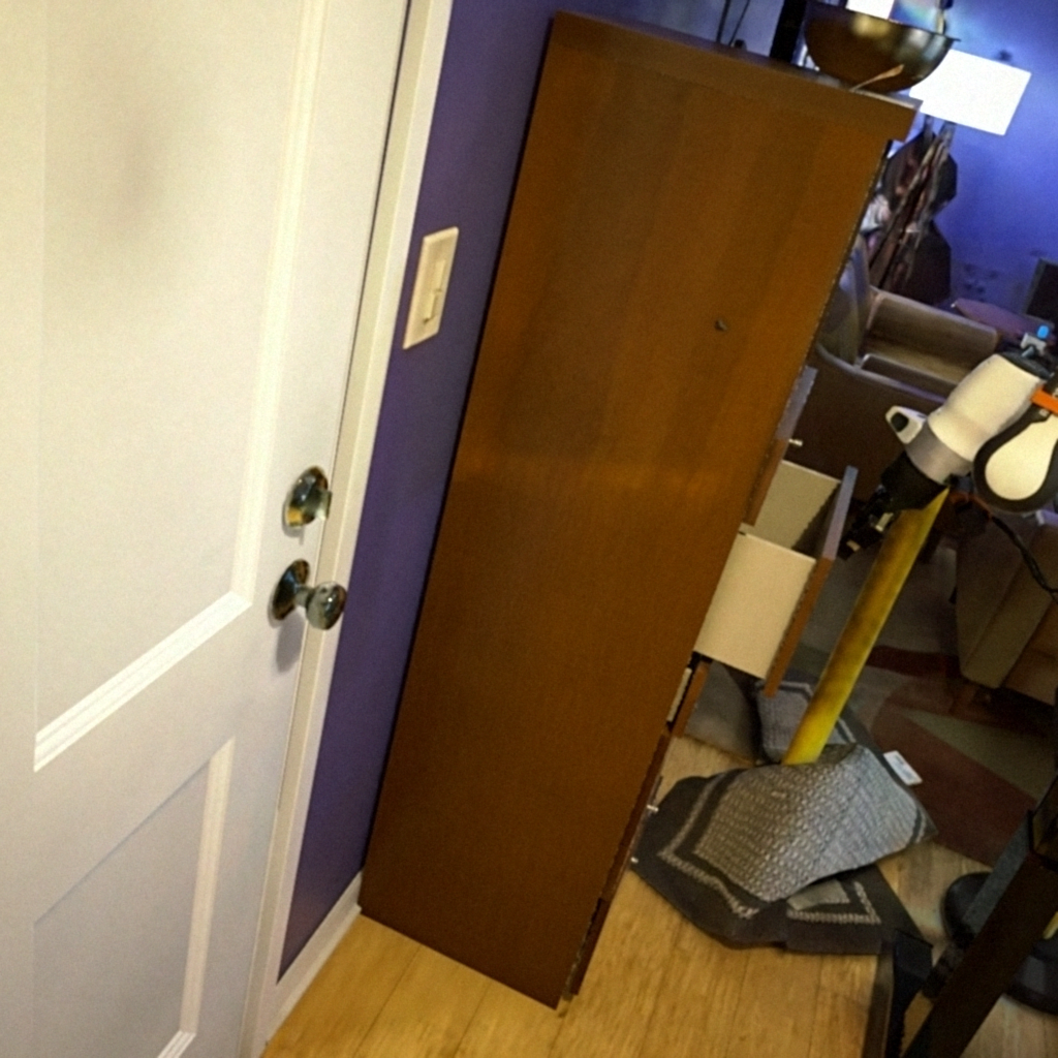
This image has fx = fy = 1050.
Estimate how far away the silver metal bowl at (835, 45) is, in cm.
124.0
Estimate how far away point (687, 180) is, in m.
1.20
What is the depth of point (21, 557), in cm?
69.0
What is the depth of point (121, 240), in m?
0.69
